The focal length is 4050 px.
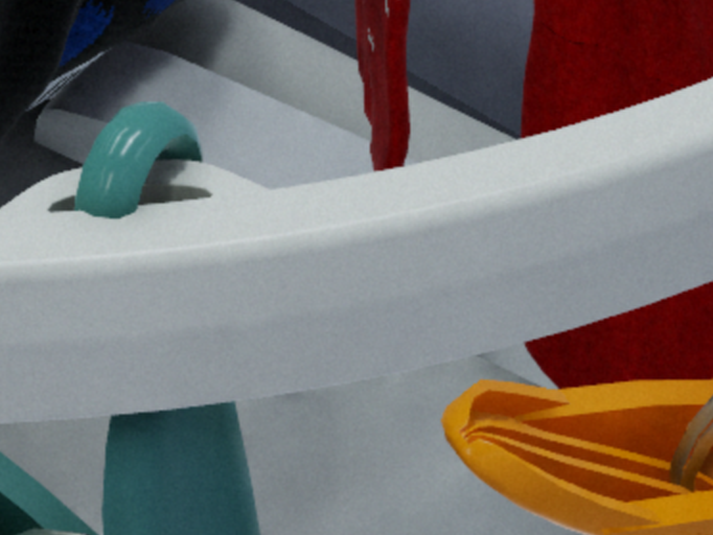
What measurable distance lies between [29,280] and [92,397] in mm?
11

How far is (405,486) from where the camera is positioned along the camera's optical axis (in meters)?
0.86

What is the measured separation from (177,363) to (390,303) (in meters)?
0.01

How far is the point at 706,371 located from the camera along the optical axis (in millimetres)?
731

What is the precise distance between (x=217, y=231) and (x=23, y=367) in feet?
0.05

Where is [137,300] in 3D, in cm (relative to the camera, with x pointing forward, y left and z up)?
(26.7, 1.4, -0.2)

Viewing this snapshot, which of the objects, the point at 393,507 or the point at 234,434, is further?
the point at 393,507

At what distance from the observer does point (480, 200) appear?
27.0 cm

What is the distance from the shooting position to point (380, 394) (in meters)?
0.88

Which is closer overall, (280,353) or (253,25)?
(280,353)

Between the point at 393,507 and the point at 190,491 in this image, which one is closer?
the point at 190,491

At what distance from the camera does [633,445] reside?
332 millimetres

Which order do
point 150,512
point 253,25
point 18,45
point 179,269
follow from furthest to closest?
point 253,25 > point 18,45 > point 150,512 > point 179,269

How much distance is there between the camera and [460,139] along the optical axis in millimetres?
932

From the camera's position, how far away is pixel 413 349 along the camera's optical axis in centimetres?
27.6

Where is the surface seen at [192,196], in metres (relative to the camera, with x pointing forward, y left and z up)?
(0.273, 0.011, 0.005)

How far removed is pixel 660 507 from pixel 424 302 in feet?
0.17

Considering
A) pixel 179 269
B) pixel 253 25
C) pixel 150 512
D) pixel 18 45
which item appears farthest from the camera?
pixel 253 25

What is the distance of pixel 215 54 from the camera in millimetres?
949

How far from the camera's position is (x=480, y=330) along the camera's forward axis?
0.28m

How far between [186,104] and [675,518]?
603 millimetres

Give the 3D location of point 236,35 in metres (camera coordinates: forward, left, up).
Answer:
(0.953, 0.028, 0.054)
